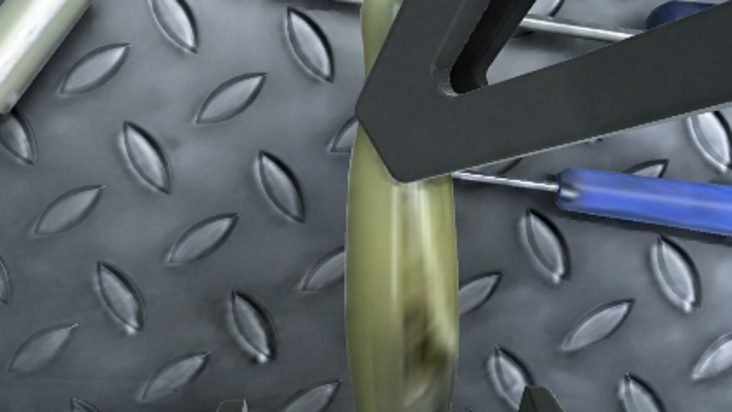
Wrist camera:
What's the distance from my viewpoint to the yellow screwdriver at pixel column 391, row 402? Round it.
12 centimetres
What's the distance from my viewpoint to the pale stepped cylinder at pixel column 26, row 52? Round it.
23 centimetres
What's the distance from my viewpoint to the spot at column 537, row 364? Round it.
26 centimetres
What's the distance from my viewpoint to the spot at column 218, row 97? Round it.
25 centimetres
